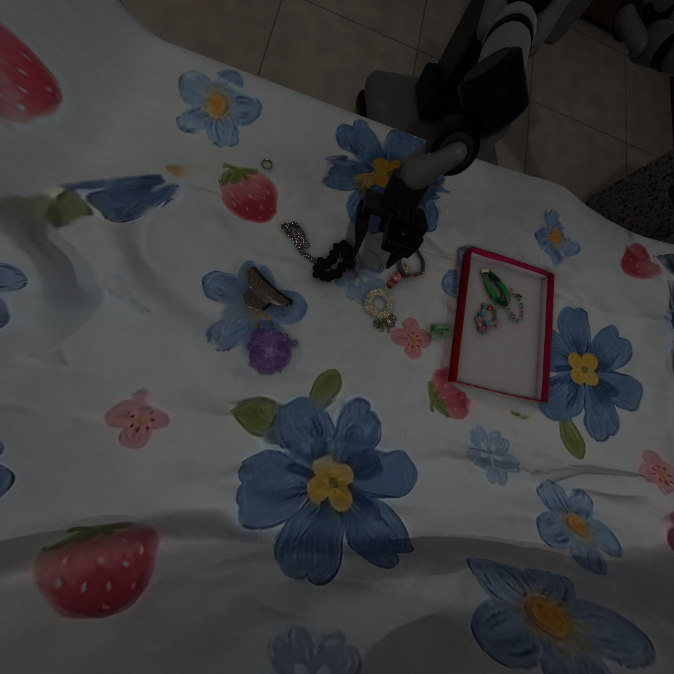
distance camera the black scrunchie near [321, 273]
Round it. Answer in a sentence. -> Its depth is about 52cm.
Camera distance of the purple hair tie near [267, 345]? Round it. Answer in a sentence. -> It's about 48cm away.
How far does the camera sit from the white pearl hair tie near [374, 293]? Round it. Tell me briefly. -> Estimated at 55cm.
